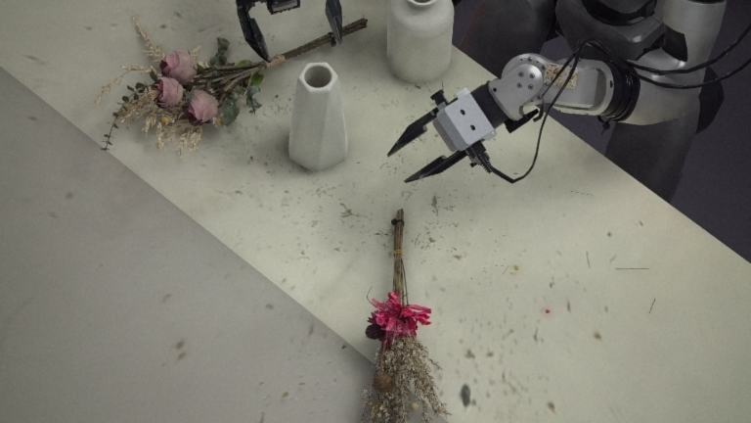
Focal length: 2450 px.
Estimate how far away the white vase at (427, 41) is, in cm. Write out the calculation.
True size ≈ 7.6 cm
Edges: (387, 41), (451, 41)
Apparent size = 451 - 387 = 64 px
Depth = focal length * true size / apparent size = 2450 * 7.6 / 64 = 290.9 cm
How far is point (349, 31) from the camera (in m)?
2.920
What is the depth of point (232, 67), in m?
2.877
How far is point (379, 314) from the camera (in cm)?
267.9
